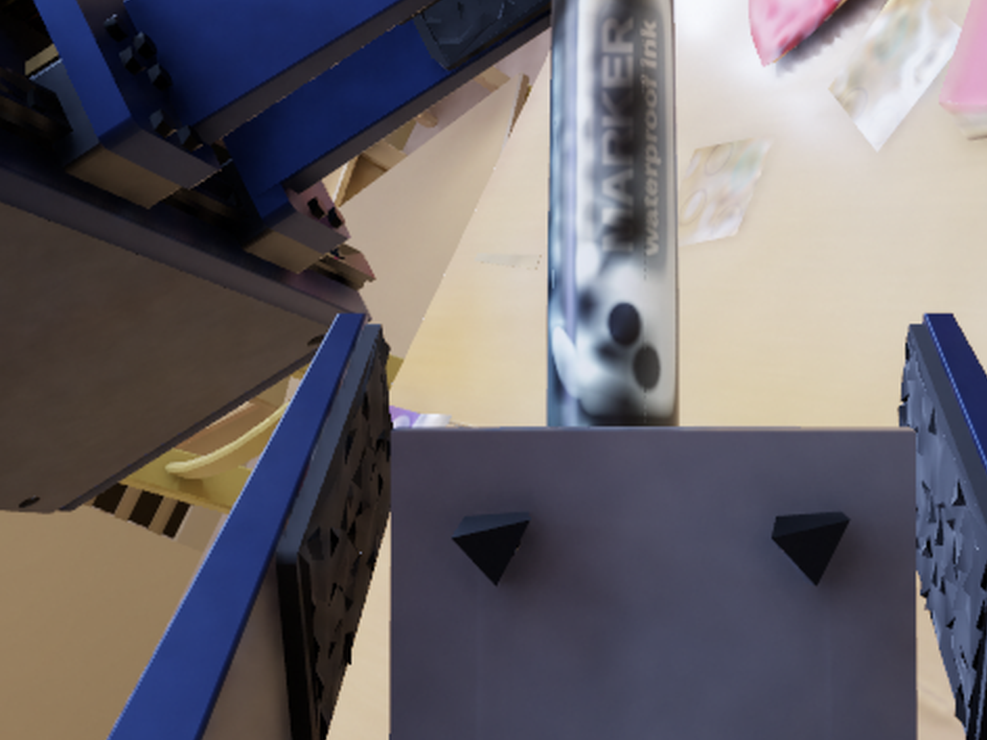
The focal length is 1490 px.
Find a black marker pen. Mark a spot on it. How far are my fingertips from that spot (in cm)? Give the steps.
Where the fingertips would meet: at (645, 409), depth ~ 19.0 cm
Black marker pen: at (607, 82), depth ~ 23.2 cm
Forward = object depth - fingertip depth = 23.2 - 19.0 = 4.2 cm
Right of the fingertips ~ -0.6 cm
Down from the fingertips ~ -4.6 cm
Total distance = sqrt(forward**2 + right**2 + down**2) = sqrt(4.2**2 + (-0.6)**2 + (-4.6)**2) = 6.3 cm
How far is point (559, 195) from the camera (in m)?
0.232
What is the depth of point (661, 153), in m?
0.233
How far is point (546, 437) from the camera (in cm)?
7.6
